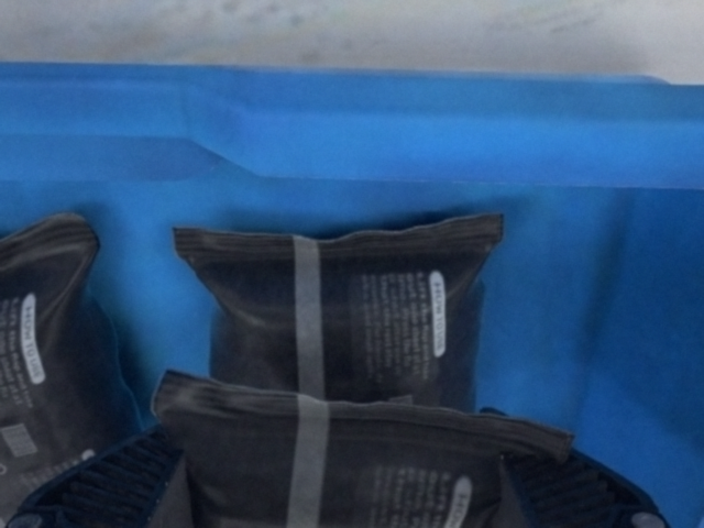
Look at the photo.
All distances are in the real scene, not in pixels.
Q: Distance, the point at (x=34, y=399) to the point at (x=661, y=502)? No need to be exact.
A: Approx. 18 centimeters.
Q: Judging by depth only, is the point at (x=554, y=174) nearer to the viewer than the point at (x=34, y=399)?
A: Yes.
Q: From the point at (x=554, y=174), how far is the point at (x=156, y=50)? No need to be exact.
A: Approx. 11 centimeters.
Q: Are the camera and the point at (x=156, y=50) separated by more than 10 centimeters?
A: Yes.
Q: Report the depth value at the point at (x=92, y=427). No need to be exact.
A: Approx. 21 centimeters.
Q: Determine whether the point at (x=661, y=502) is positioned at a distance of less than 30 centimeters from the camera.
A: Yes.
